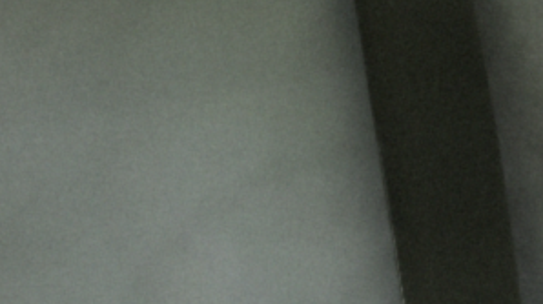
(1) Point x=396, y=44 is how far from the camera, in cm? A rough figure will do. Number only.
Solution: 25
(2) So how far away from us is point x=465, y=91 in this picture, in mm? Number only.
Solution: 238
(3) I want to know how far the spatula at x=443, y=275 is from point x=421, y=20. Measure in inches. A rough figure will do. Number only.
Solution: 3
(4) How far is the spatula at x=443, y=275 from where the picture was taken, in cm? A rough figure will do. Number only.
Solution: 20
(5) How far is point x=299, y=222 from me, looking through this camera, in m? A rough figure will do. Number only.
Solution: 0.24
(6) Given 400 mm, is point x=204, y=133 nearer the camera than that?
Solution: Yes
